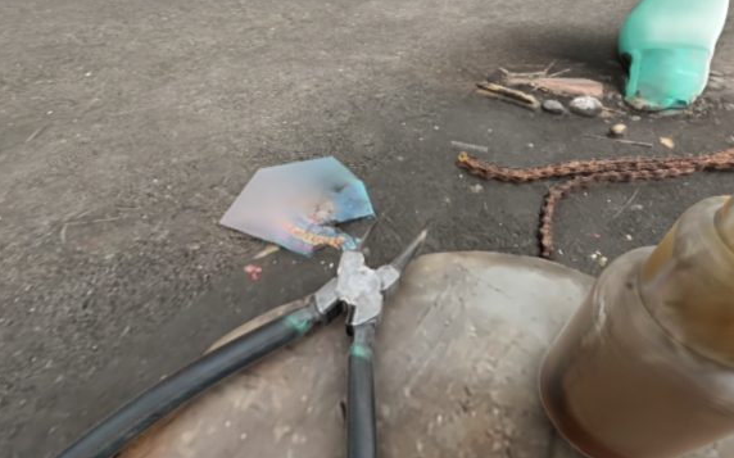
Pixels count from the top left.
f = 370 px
Is the brownish bottle located at (x=696, y=376) nearer the camera than the rusty chain located at (x=544, y=237), or is it the reverse? Reply in plain English.

Of the brownish bottle located at (x=696, y=376) and the rusty chain located at (x=544, y=237), the one in front from the camera's view is the brownish bottle.

What is the depth separation between the plastic scrap located at (x=315, y=203) and the spot at pixel (x=34, y=44), the farther of the two? Reply in plain English.

The range offset of the spot at pixel (x=34, y=44) beyond the plastic scrap located at (x=315, y=203) is 35.9 cm.

Looking at this photo, is the dark grey handled pliers located at (x=263, y=340) or the spot at pixel (x=175, y=163) farther from where the picture was taken? Reply in plain English.

Comparing the dark grey handled pliers located at (x=263, y=340) with the spot at pixel (x=175, y=163), the object at greater depth is the spot at pixel (x=175, y=163).

Assess if the spot at pixel (x=519, y=108) is at a larger distance from the camera than the spot at pixel (x=236, y=152).

Yep

I want to know how far the spot at pixel (x=91, y=113) is from the camera. Reply in plain English.

The spot at pixel (x=91, y=113) sits 43.3 cm from the camera.

Work out how far the spot at pixel (x=537, y=196) is from the camera's viewpoint. Reply in plain English.

In this image, the depth of the spot at pixel (x=537, y=196) is roughly 29.9 cm.

How far into the scene is the spot at pixel (x=3, y=367), counting from the camera? Reply in plain English.

By my estimate, the spot at pixel (x=3, y=367) is 18.6 cm from the camera.

